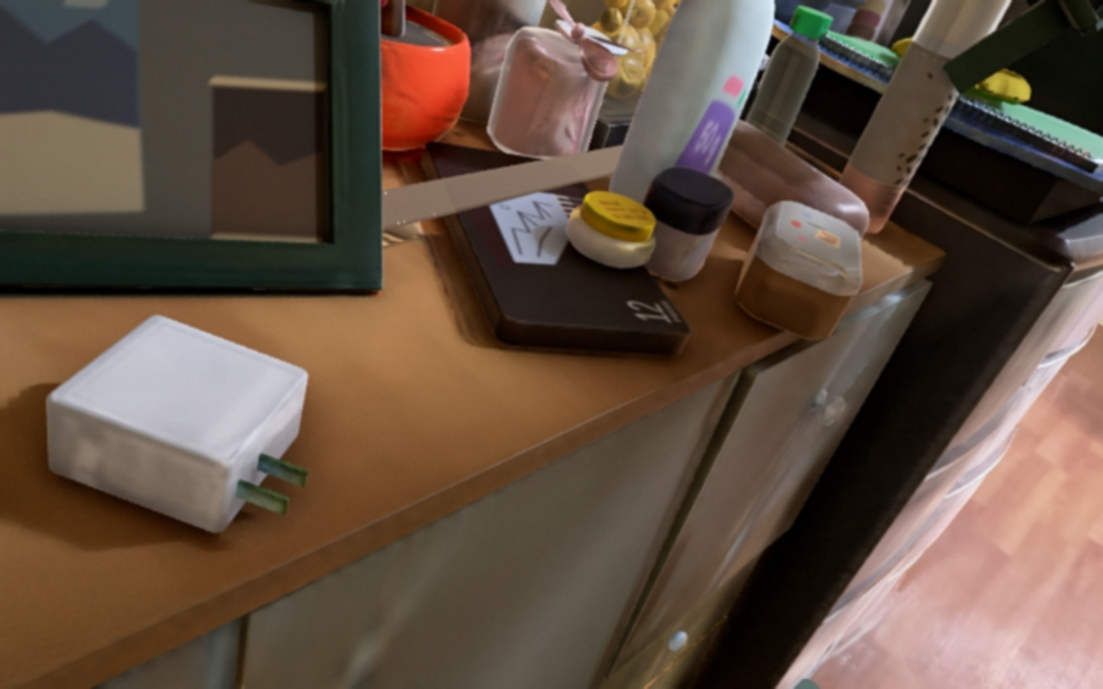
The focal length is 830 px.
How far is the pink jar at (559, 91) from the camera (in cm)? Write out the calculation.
Real span ≈ 7.1 cm
Edges: (504, 57), (597, 115)
Apparent span = √((597 - 504)² + (115 - 57)²) = 110 px
Depth = focal length × real span / apparent span = 830 × 7.1 / 110 = 53.6 cm
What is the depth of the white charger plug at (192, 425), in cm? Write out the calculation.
Real span ≈ 6.5 cm
Edges: (67, 379), (279, 458)
Apparent span = √((279 - 67)² + (458 - 379)²) = 226 px
Depth = focal length × real span / apparent span = 830 × 6.5 / 226 = 23.9 cm
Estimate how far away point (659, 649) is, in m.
0.73
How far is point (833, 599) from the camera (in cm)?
81.5
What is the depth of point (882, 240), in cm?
65.0
